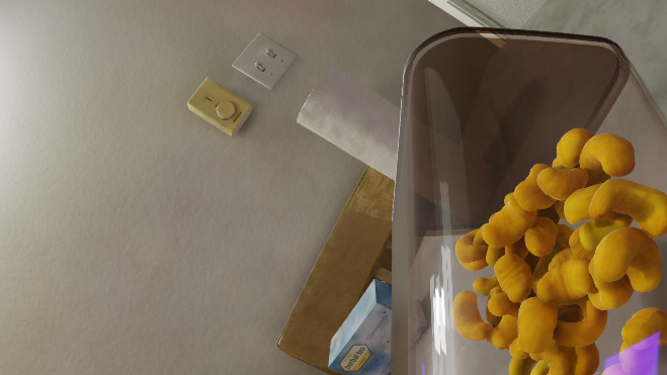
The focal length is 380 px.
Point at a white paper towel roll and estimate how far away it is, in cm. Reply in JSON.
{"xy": [322, 112], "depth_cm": 47.7}
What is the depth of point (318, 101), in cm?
47.2
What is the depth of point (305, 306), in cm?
60.6
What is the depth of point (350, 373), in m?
0.449
